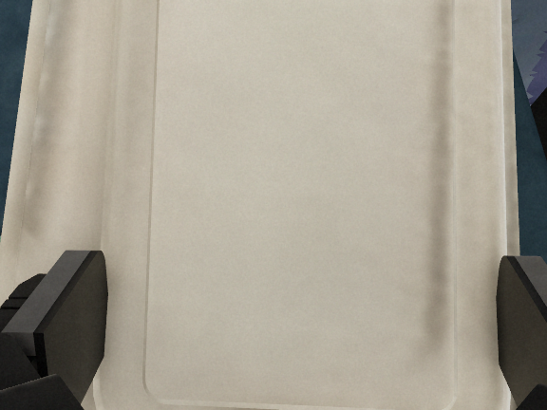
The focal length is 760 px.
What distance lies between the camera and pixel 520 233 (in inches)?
11.04

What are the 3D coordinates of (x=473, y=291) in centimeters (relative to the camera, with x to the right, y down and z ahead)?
(4.0, 1.8, 15.2)

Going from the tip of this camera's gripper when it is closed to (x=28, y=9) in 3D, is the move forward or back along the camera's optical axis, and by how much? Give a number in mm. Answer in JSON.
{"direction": "forward", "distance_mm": 148}

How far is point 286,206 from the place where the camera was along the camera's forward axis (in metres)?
0.157

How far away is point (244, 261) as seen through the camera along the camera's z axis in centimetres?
15.4

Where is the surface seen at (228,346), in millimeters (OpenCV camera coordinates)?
(-9, 28, 150)

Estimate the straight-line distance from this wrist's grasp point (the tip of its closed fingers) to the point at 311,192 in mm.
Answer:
20

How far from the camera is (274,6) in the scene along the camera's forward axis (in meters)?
0.168

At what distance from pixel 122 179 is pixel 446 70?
7.3 cm

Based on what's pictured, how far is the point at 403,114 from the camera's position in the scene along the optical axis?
16.0 centimetres

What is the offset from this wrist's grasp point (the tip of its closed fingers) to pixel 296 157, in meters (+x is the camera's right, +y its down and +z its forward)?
(-0.001, -0.028, 0.003)

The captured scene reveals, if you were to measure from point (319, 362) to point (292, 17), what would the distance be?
0.246ft

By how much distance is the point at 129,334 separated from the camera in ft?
0.503

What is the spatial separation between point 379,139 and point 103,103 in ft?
0.216

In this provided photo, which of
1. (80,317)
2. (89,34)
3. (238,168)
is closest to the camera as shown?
(80,317)

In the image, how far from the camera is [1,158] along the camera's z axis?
289mm

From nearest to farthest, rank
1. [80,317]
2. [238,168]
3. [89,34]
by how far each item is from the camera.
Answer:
[80,317] → [238,168] → [89,34]

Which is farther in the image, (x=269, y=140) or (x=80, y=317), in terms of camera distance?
(x=269, y=140)

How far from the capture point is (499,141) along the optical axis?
0.540 ft

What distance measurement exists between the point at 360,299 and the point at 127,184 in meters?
0.055

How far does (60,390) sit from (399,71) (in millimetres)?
103

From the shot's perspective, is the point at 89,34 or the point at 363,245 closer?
the point at 363,245

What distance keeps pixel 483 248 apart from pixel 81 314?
3.17 inches

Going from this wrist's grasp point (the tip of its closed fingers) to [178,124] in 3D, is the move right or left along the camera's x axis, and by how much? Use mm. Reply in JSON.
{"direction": "left", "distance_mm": 26}

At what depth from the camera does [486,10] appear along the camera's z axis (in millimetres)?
168

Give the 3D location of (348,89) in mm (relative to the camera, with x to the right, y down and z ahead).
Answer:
(16, -25, 162)
